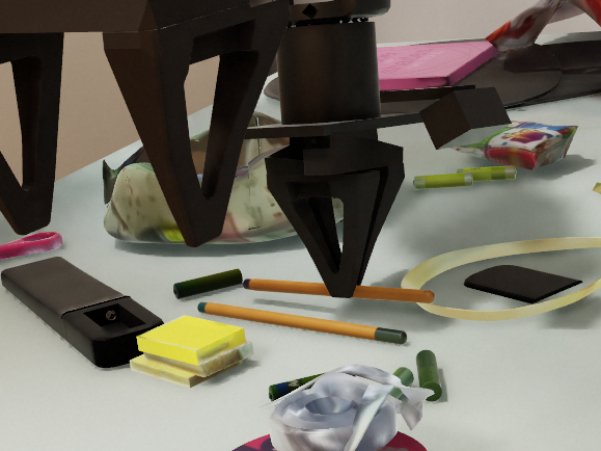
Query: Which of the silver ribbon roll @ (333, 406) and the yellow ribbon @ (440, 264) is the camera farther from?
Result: the yellow ribbon
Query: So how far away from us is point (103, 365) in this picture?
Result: approximately 76.2 cm
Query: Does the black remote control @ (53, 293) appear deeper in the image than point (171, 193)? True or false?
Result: true
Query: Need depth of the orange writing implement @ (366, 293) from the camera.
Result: approximately 78.6 cm
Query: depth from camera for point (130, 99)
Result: approximately 40.5 cm
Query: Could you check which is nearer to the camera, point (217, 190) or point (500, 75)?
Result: point (217, 190)
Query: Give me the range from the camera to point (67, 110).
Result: approximately 207.4 cm
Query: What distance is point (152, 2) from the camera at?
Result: approximately 38.4 cm
